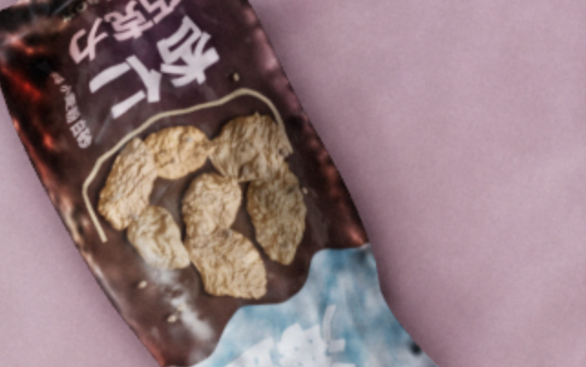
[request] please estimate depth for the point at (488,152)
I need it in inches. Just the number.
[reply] 24.0
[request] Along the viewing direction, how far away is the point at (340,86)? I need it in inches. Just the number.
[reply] 24.0
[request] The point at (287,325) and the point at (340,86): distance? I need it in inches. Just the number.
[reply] 3.8
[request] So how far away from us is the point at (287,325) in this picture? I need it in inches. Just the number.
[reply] 22.0
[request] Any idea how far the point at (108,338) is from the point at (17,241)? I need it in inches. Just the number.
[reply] 1.8
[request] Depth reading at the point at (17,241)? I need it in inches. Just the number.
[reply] 23.0
